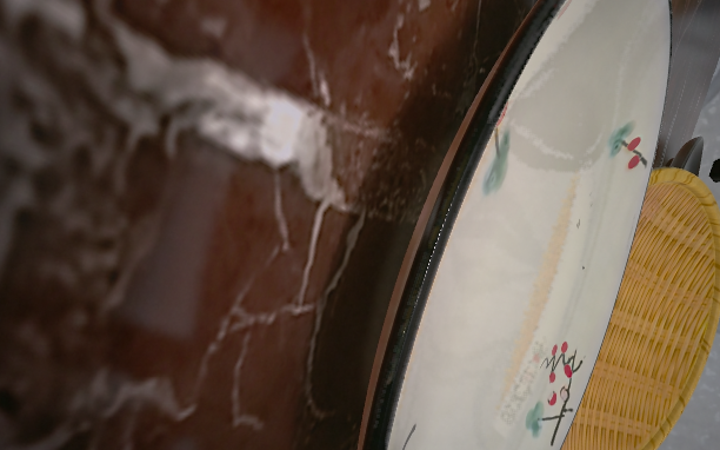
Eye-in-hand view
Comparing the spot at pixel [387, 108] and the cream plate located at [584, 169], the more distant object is the cream plate located at [584, 169].
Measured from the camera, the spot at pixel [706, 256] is 29.4cm away.
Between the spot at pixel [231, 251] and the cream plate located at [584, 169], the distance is 14.5cm.
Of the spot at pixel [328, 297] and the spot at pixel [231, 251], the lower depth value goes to the spot at pixel [231, 251].
